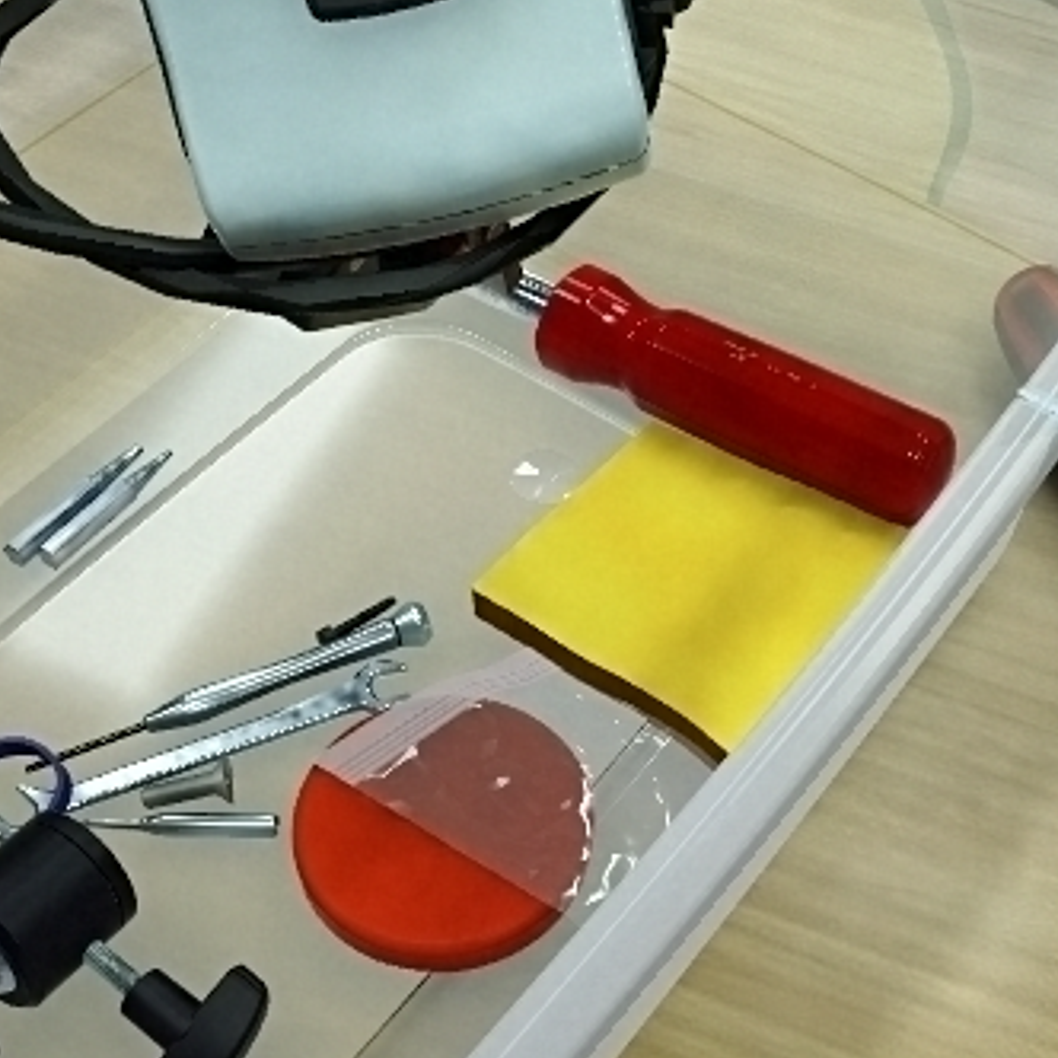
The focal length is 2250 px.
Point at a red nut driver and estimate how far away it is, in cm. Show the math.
Pixel: (798, 403)
Endpoints: (685, 432), (731, 328)
Span in pixels = sqrt((731 - 685)**2 + (432 - 328)**2) = 114 px
Real span ~ 2.8 cm
Depth = focal length * real span / span in pixels = 2250 * 2.8 / 114 = 55.3 cm
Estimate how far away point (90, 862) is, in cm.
43.6
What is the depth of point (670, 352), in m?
0.542
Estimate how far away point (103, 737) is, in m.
0.483
